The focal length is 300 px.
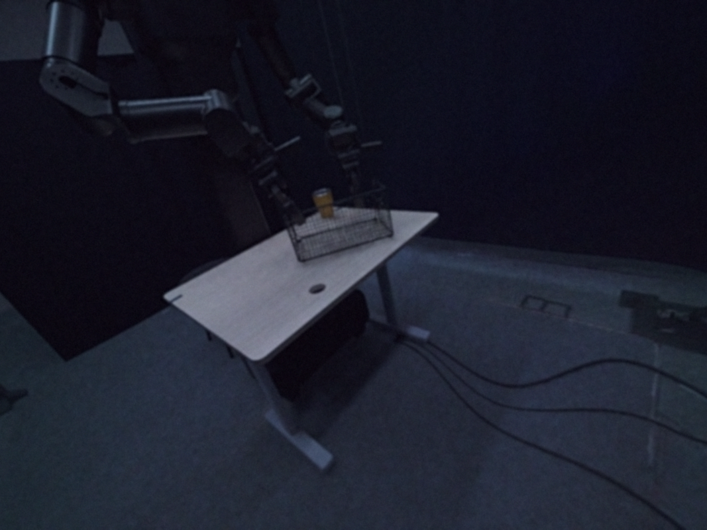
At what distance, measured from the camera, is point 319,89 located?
3.796 ft

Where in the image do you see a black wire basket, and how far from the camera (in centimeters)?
(383, 222), 107.8 centimeters

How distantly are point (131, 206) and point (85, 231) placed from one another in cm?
29.9

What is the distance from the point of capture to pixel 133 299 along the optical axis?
2.165 metres

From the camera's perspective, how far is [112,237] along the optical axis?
2026mm

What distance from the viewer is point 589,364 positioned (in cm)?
109.7

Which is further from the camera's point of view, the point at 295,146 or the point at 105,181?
the point at 105,181

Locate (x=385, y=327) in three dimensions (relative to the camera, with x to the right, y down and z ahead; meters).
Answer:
(0.169, 0.319, 1.512)

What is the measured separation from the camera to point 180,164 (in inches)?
89.09

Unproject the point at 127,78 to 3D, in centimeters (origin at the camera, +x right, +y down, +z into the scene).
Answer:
(-145.0, -119.8, 197.8)

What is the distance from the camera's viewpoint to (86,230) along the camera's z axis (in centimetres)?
193.3

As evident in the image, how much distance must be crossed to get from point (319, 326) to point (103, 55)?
2119mm

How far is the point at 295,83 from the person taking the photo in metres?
1.146

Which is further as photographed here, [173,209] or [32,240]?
[173,209]

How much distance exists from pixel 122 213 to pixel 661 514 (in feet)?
9.222

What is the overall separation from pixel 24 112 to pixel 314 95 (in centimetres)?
171.7

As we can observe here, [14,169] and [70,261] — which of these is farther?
[70,261]

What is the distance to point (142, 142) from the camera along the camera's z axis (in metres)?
2.063
